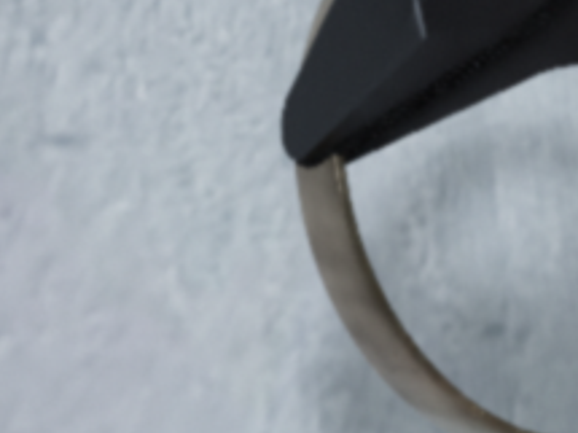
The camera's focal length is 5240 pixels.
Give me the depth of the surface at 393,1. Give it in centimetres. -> 52.3 cm
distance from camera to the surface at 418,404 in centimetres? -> 54.7 cm
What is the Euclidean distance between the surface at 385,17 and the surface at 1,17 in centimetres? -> 6.9 cm
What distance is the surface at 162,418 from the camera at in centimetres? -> 58.7 cm
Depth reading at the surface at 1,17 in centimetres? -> 57.9 cm
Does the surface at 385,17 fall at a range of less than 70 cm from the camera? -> yes
